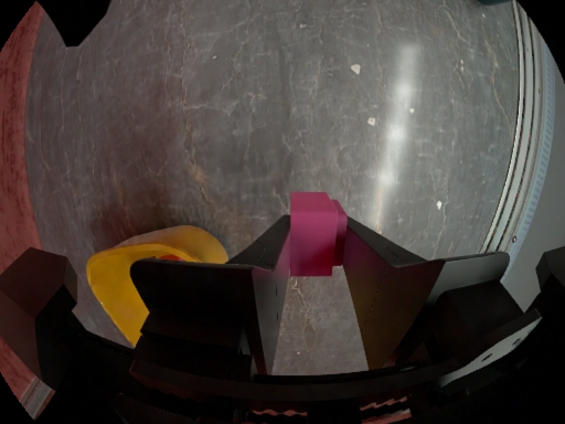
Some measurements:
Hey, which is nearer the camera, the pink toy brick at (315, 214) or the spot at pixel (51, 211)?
The pink toy brick at (315, 214).

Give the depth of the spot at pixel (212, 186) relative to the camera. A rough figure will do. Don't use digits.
Eight inches.

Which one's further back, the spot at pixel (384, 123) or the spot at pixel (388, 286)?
The spot at pixel (384, 123).

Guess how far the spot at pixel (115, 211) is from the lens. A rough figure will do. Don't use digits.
Eight inches.

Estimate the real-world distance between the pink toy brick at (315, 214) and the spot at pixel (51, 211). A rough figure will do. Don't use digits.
Fifteen inches.

